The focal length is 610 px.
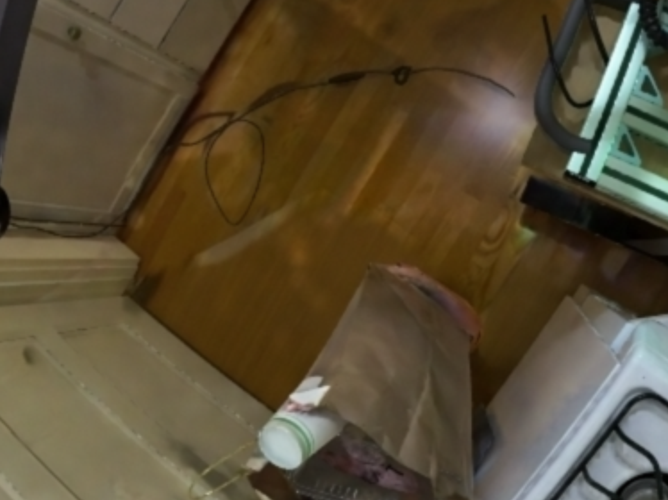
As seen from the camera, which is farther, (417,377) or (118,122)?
(118,122)

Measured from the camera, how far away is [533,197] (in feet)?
4.429

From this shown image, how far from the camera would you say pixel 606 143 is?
61.0 centimetres

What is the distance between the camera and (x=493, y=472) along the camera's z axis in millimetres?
848

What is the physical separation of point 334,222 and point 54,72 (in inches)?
32.19

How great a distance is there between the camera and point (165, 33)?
1487 millimetres

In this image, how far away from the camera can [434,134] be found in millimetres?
1558

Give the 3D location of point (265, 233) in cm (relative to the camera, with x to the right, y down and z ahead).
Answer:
(-19.3, -4.6, 169.6)

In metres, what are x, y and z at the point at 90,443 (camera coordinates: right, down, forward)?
(-0.490, 0.382, 1.106)

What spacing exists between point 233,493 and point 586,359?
805mm

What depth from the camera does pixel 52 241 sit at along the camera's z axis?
1.520 metres

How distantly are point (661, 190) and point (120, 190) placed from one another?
153.4cm

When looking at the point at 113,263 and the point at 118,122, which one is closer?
the point at 118,122

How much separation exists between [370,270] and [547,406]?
34.6cm

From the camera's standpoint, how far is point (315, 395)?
27.95 inches

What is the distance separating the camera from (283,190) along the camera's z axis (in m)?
1.682

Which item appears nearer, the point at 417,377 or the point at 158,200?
the point at 417,377
